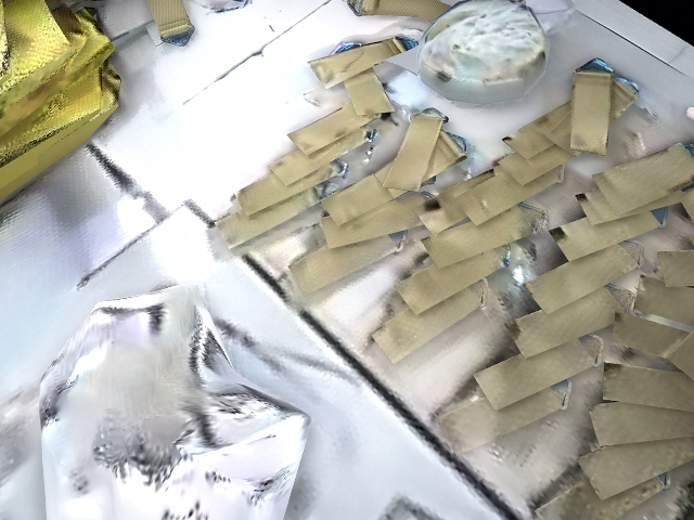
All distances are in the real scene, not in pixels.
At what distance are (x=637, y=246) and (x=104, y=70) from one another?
0.634 m

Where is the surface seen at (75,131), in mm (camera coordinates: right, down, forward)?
(-307, -145, 926)

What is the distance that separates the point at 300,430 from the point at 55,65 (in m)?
0.490

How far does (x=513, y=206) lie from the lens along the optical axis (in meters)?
0.850

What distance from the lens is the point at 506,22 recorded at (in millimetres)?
915

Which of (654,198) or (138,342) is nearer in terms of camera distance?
(138,342)

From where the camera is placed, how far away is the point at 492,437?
0.736 m

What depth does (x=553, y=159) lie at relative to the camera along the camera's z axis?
0.869 meters

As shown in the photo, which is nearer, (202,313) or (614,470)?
(614,470)

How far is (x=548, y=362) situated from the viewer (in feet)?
2.501

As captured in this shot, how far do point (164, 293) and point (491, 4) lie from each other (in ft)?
1.600

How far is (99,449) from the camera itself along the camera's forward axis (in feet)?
2.224

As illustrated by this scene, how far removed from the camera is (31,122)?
916 mm

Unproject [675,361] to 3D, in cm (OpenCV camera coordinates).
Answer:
(29.6, 9.2, 74.0)

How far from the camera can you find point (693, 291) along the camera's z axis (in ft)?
2.587

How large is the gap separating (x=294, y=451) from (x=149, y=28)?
58.3 cm

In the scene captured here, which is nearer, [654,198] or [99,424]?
[99,424]
